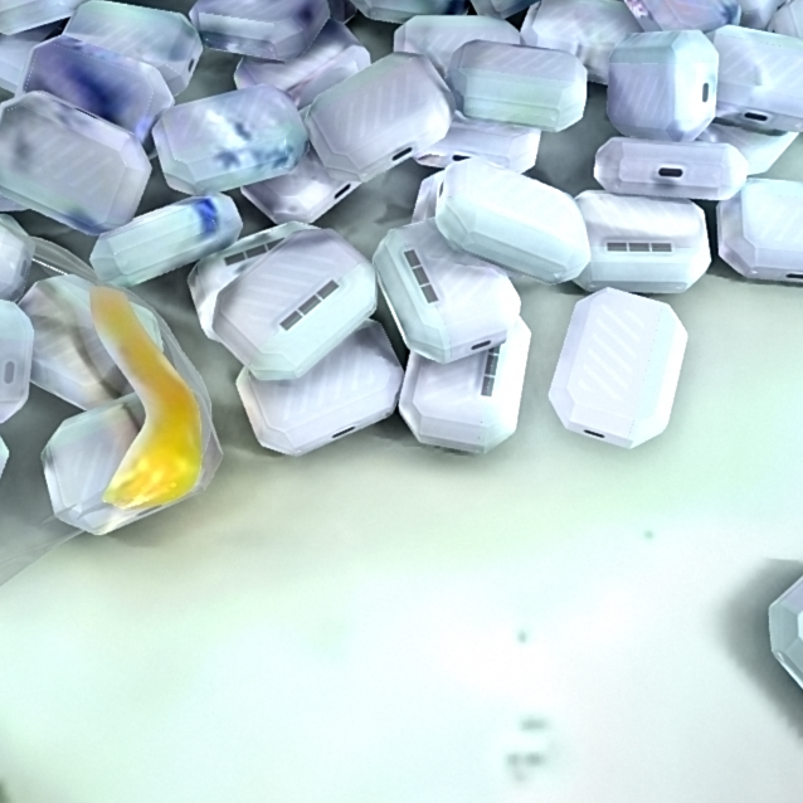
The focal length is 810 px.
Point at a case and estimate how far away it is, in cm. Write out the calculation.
Position in the image: (306, 278)
Endpoints: (235, 355), (356, 249)
Apparent size = √((356 - 235)² + (355 - 249)²) = 161 px
Real size ≈ 5.8 cm
Distance from the camera = focal length · real size / apparent size = 810 · 5.8 / 161 = 29.2 cm
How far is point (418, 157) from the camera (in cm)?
34.4
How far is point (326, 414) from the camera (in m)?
0.291
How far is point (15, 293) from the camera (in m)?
0.327
